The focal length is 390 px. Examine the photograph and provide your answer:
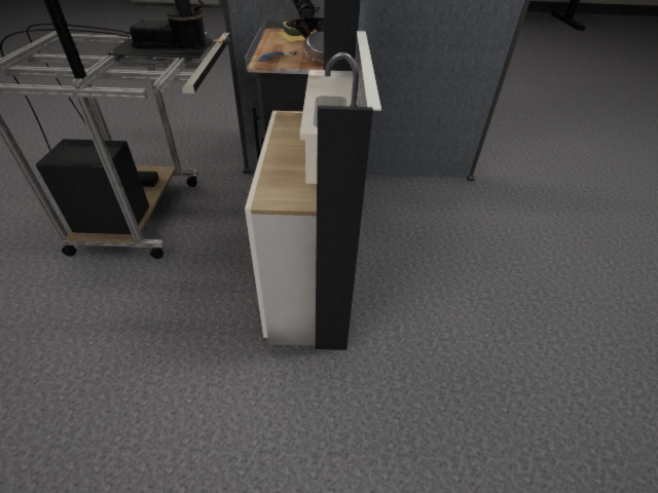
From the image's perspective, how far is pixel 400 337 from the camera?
3.744ft

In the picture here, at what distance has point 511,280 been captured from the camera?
4.334ft

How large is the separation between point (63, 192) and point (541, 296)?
5.063 ft

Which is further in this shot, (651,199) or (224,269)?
(651,199)

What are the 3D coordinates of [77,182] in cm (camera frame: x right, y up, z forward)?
(-75.0, 19.2, 116.2)

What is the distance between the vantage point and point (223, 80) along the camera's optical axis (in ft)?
8.459

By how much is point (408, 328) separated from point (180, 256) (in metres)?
0.810

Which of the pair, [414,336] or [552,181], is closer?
[414,336]

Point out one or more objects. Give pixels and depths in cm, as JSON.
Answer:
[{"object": "white cabinet", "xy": [271, 121], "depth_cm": 107.6}]

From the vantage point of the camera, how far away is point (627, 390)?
103.8cm

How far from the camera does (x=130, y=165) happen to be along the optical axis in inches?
49.80

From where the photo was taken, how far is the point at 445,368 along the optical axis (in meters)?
1.072

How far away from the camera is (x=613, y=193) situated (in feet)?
5.675

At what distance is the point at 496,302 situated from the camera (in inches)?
49.18

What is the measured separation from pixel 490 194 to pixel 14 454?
1775mm

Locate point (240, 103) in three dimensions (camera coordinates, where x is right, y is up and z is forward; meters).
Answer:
(-0.355, 0.573, 1.556)

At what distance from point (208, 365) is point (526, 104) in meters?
2.416

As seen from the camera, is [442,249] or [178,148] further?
[178,148]
